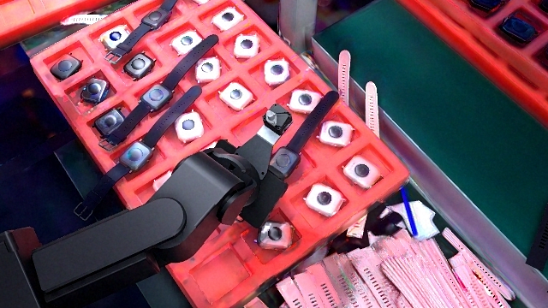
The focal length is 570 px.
Of the point at <74, 273> and the black watch at <280, 162>, which is a longer way from the camera? -> black watch at <280, 162>
Of the point at <261, 153> and the red tray at <519, 92>, which is a longer way from the camera? -> red tray at <519, 92>
What's the depth of the point at <410, 155> in this frame in mm? -> 806
how far away is the point at <136, 59> from the camera in this shot
(in mm) -> 889
Tell me how far it is between the black watch at <280, 162> and the red tray at <519, 92>. (in mm) -> 356
Give me the range from the camera to the point at <153, 26>. (in mm) -> 906
Could you work out the distance between the point at <74, 273> and the point at <281, 42> in mm? -> 510
From the camera, how far is the point at <121, 109> in mm? -> 856
